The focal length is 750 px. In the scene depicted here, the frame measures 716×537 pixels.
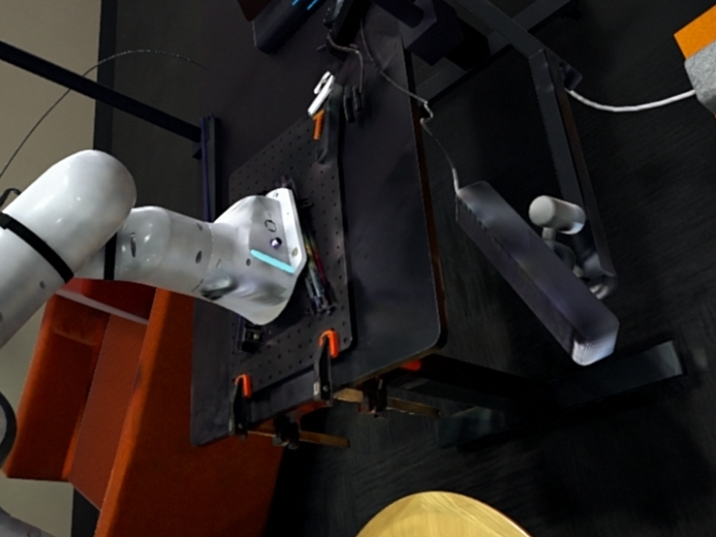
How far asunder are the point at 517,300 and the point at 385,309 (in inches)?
33.49

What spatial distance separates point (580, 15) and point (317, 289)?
3.964ft

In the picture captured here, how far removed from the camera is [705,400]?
1427mm

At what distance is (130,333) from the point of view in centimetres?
236.4

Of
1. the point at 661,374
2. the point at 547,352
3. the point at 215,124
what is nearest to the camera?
the point at 661,374

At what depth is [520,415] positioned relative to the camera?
1607 mm

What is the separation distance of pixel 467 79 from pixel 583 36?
341 millimetres

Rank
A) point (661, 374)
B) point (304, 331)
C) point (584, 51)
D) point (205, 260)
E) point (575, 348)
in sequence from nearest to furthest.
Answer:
point (575, 348)
point (205, 260)
point (304, 331)
point (661, 374)
point (584, 51)

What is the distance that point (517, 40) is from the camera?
78.0cm

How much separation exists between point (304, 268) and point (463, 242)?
0.935 m

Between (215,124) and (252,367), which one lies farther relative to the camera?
(215,124)

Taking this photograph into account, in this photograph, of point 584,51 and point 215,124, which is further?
point 584,51

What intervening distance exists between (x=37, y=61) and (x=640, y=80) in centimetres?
128.9

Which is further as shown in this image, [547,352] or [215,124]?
[547,352]

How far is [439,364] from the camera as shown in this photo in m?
1.348

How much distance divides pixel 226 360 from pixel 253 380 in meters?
0.119

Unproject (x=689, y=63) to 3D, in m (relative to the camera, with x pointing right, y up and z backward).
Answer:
(0.423, 0.262, -0.952)

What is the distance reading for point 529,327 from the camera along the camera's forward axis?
1773 millimetres

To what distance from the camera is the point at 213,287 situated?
108.5 cm

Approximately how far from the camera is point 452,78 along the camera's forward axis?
2.103 metres

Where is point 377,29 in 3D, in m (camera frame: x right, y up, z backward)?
(0.032, 0.395, -1.234)

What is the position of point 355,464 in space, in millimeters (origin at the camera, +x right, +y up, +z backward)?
(-8, -547, -2087)

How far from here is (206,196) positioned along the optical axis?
4.882 feet
